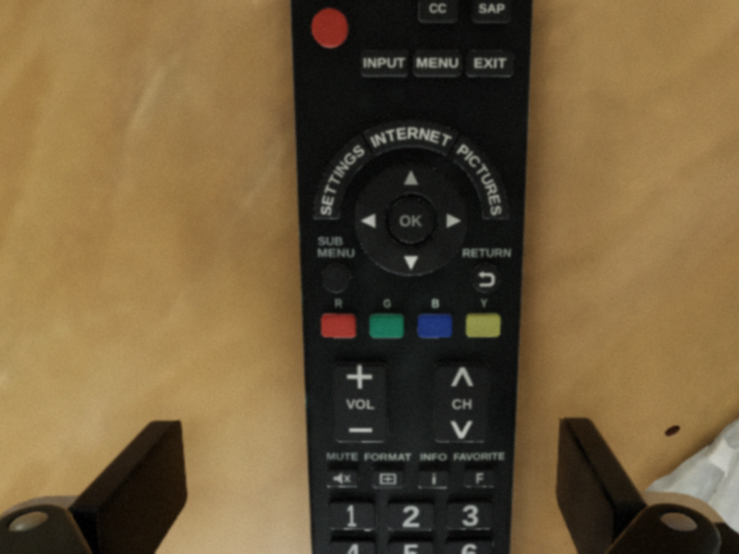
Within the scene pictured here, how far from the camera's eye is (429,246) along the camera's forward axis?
13.0 centimetres

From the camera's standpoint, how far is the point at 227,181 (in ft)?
0.521

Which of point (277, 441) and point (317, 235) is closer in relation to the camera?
point (317, 235)

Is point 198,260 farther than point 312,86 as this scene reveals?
Yes

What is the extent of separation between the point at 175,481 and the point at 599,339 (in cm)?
11.1

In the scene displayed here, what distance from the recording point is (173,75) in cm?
15.4

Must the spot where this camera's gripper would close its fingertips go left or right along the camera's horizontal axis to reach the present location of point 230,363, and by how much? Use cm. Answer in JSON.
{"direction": "left", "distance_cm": 3.9}

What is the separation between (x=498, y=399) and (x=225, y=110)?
0.097 metres

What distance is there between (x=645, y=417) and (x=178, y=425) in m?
0.122

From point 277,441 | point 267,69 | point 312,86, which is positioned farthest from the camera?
point 277,441

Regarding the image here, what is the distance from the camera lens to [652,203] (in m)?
0.152

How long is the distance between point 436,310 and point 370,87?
50 mm

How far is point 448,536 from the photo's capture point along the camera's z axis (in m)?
0.146

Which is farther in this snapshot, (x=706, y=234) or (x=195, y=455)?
(x=195, y=455)

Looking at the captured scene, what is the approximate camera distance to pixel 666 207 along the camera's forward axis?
15.2 cm

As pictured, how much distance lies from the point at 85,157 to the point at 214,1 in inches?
2.01

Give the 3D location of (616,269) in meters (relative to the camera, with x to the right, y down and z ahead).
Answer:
(0.065, -0.002, 0.156)

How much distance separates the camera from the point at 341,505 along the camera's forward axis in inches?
5.68

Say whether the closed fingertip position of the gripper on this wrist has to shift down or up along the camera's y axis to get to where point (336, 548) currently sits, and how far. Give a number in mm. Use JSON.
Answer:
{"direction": "down", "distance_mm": 26}

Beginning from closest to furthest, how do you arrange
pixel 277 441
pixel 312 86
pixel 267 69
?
pixel 312 86, pixel 267 69, pixel 277 441

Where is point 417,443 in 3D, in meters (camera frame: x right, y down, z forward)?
(0.011, 0.039, 0.141)

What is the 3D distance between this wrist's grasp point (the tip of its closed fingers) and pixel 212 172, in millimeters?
78

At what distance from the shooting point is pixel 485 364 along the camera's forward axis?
0.443 ft

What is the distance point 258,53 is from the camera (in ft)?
0.498

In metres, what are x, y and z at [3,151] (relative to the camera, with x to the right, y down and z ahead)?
(-0.093, -0.032, 0.161)

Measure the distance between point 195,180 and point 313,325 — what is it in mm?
53

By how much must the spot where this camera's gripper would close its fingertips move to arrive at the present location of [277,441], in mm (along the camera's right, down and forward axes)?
(-27, 7, 19)
